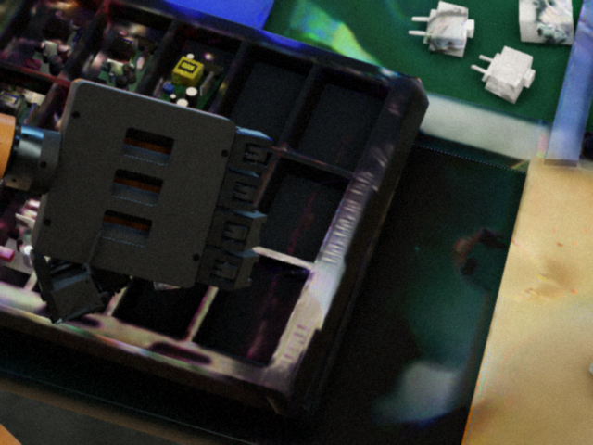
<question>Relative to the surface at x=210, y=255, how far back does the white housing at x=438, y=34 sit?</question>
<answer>Roughly 0.40 m.</answer>
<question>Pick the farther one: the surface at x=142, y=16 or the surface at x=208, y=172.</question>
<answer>The surface at x=142, y=16.</answer>
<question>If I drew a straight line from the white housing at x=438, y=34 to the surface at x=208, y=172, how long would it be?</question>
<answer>Roughly 0.48 m.</answer>
